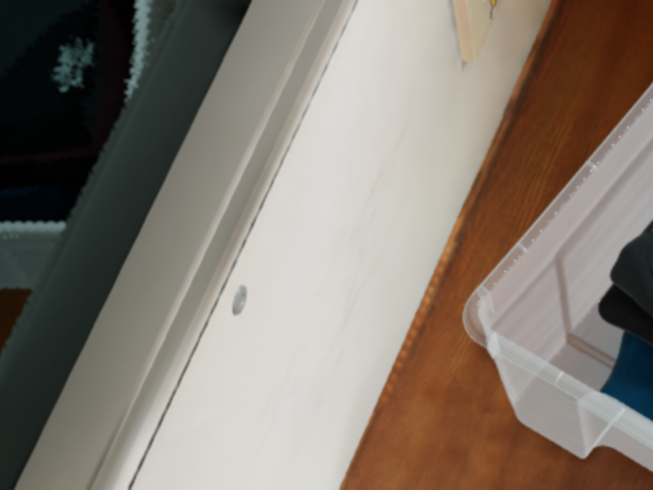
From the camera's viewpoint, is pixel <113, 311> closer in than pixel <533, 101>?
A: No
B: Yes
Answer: B
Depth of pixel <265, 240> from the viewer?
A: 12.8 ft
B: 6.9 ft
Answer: B
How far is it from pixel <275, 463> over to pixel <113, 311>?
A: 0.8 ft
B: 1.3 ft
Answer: A
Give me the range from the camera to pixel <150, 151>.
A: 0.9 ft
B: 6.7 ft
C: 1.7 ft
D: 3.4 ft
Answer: B
